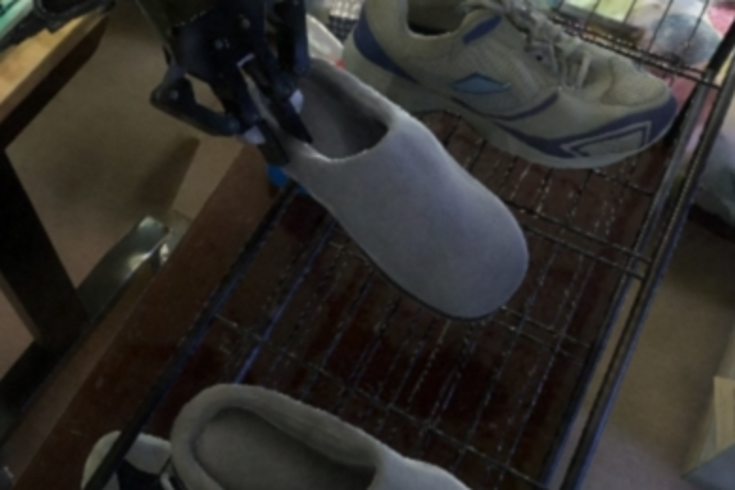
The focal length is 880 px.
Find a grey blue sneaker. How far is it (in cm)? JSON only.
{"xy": [516, 91], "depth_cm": 69.0}
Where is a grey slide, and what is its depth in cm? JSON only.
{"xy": [308, 468], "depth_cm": 58.5}
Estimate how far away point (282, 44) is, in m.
0.65
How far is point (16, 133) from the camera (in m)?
1.22
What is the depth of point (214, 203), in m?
1.10
